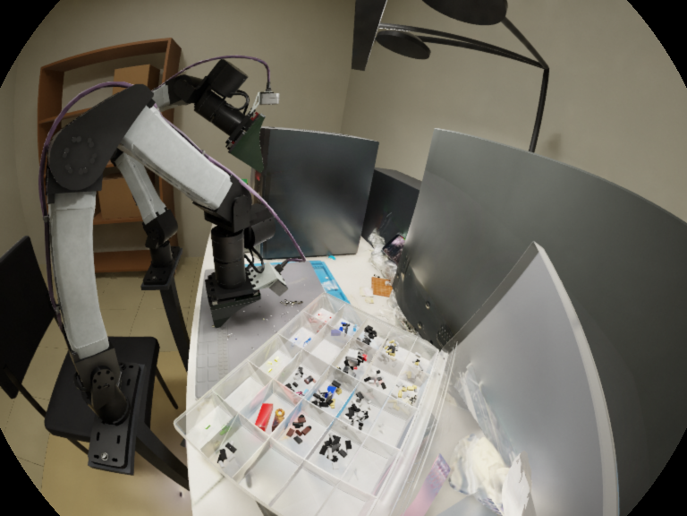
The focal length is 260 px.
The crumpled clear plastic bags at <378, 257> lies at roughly 82 cm from the camera.
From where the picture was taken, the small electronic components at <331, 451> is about 25 cm away.
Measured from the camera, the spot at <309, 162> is 67 cm away.
